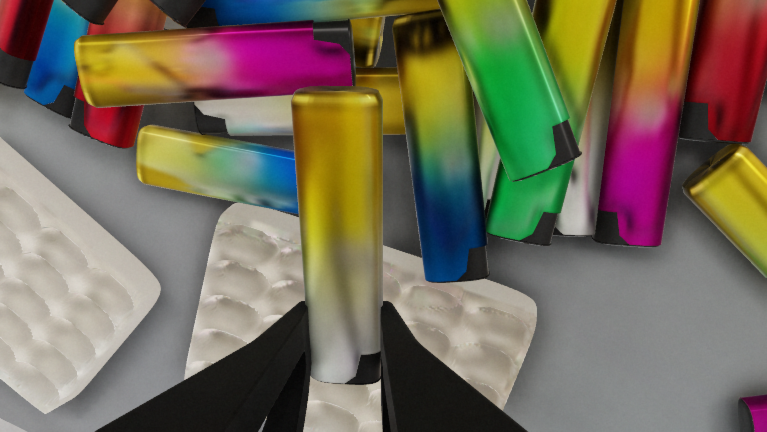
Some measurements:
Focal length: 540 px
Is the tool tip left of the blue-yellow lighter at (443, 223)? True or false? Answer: True
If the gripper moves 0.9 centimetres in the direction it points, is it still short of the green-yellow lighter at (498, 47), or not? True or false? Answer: True
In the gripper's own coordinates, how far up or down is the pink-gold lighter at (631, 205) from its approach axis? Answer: Up by 2.3 centimetres
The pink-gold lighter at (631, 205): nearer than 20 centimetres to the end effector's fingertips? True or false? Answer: True
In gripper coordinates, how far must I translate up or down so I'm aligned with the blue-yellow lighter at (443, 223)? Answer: Up by 1.9 centimetres
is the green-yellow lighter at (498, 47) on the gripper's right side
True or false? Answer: True
